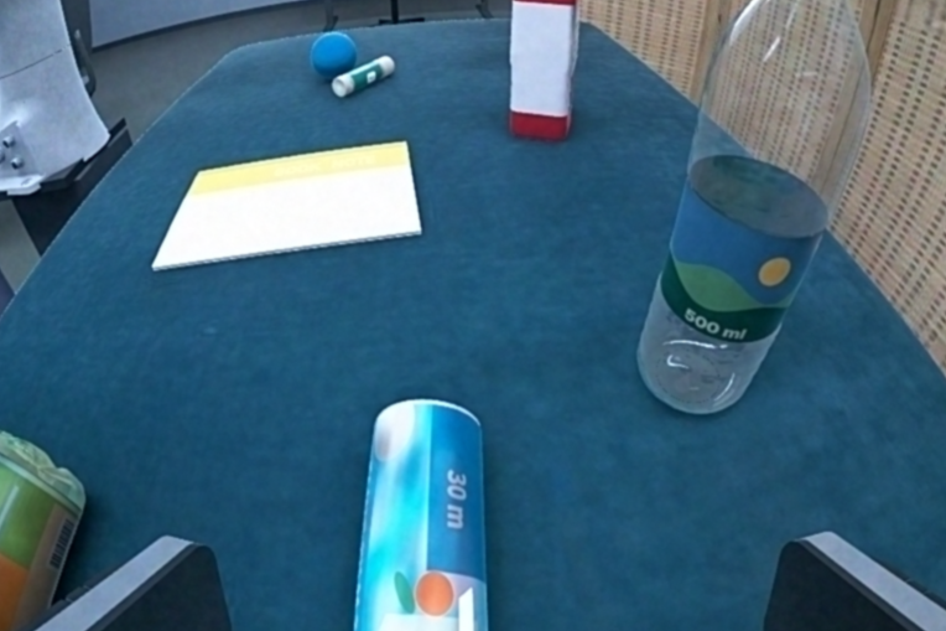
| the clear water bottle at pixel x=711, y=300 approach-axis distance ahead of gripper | 0.126 m. |
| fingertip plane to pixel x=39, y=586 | 0.061 m. |
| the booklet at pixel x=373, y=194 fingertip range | 0.364 m. |
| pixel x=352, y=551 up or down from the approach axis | Down. |
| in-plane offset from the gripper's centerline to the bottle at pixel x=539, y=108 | 0.046 m right and 0.213 m up. |
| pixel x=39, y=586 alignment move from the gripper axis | 0.195 m left and 0.088 m down. |
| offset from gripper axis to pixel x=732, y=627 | 0.100 m right and 0.098 m down. |
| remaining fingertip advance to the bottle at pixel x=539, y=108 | 0.388 m. |
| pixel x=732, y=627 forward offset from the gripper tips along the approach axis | 0.095 m. |
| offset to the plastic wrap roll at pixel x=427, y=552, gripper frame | 0.022 m left, 0.042 m down and 0.086 m forward. |
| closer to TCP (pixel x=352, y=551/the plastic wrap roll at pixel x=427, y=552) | The plastic wrap roll. |
